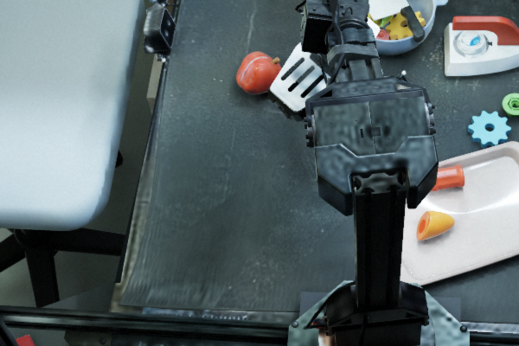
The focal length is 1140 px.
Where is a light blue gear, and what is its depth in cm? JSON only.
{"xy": [502, 126], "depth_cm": 144.9}
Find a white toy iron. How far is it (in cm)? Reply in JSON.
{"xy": [482, 45], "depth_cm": 148.8}
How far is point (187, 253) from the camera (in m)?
1.380
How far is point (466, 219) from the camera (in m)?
1.386
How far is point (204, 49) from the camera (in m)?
1.543
